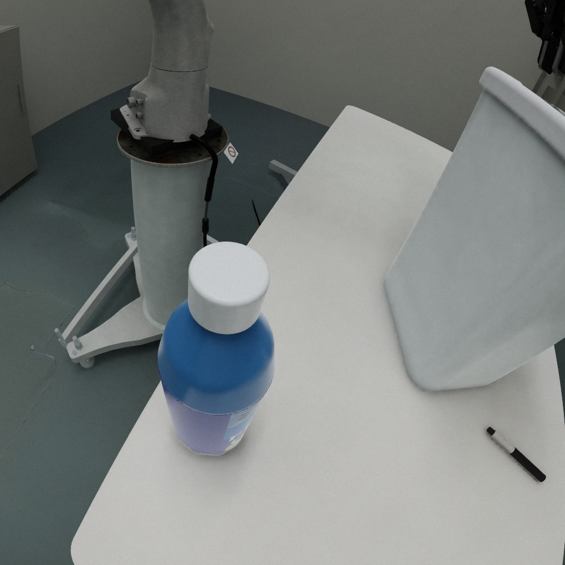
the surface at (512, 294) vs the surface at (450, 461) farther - the surface at (450, 461)
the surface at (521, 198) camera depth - 23.4 centimetres
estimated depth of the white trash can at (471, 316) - 29.4 centimetres
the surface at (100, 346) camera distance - 96.4 centimetres
